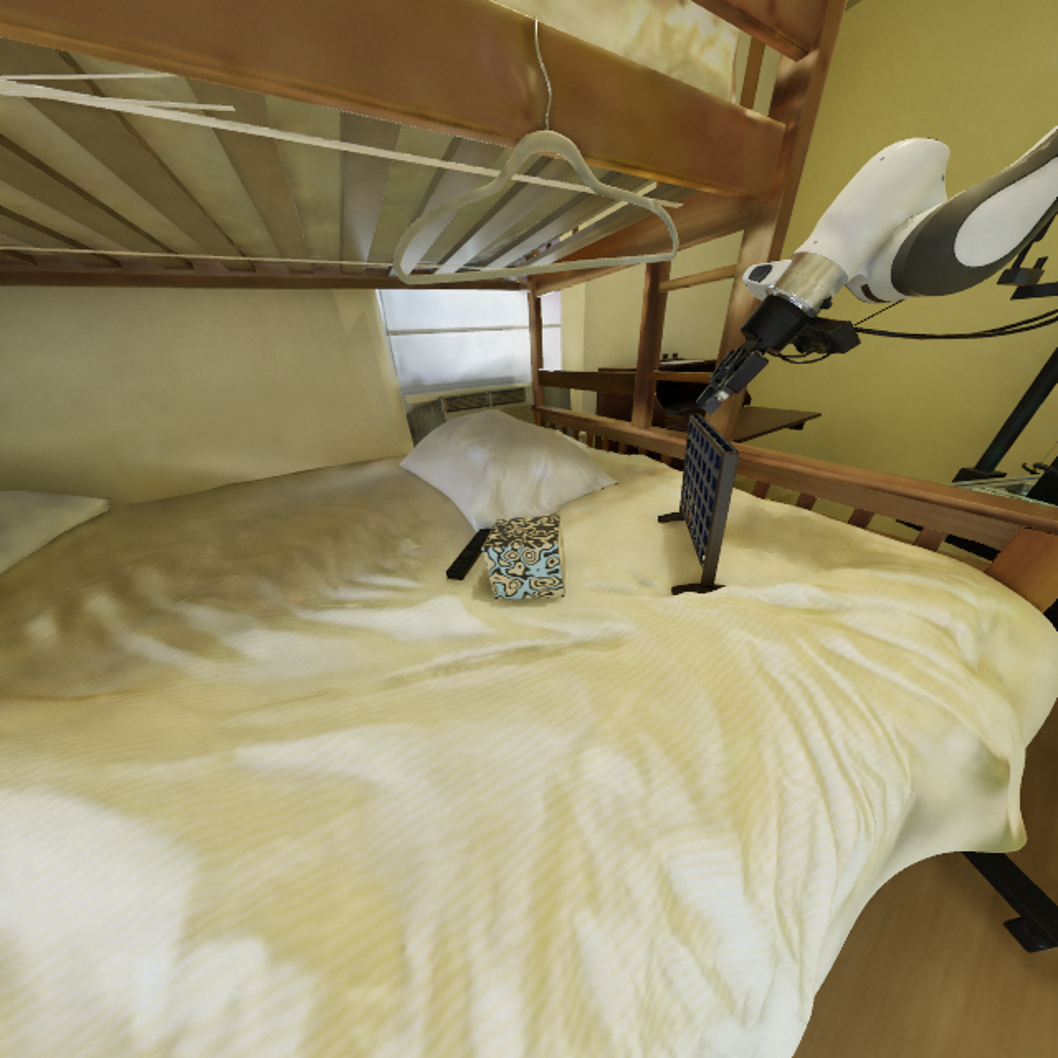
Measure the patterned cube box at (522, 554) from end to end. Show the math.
Actual size ~ 15.0 cm
Endpoints: (520, 517), (526, 598)
Size in pixels = sqrt((526 - 520)**2 + (598 - 517)**2) = 81 px
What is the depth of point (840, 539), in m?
0.585
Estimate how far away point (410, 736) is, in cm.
32.4
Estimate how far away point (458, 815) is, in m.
0.278
